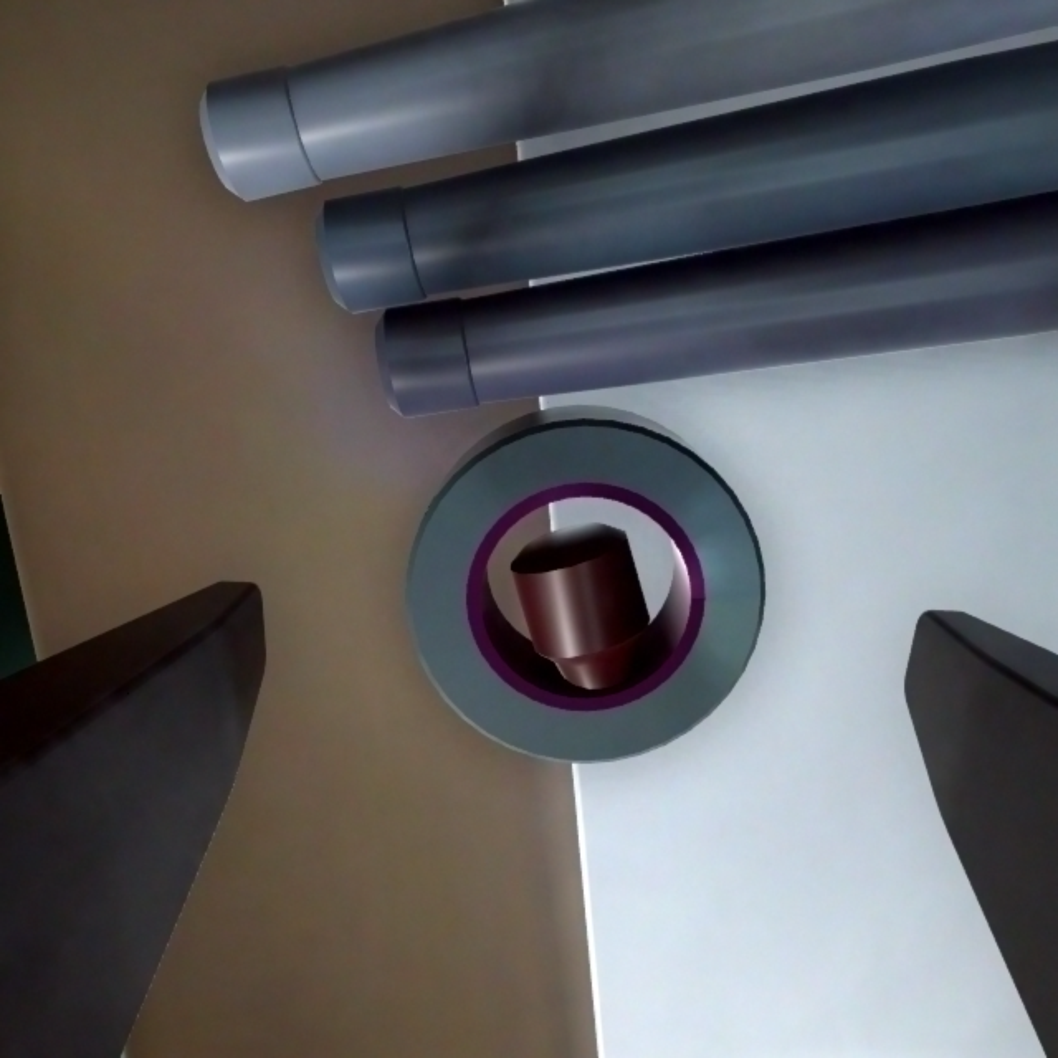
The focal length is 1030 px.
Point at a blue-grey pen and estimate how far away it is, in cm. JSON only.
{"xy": [450, 230], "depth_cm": 11.8}
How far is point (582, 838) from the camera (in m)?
0.151
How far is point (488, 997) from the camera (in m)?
0.165
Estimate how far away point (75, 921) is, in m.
0.073
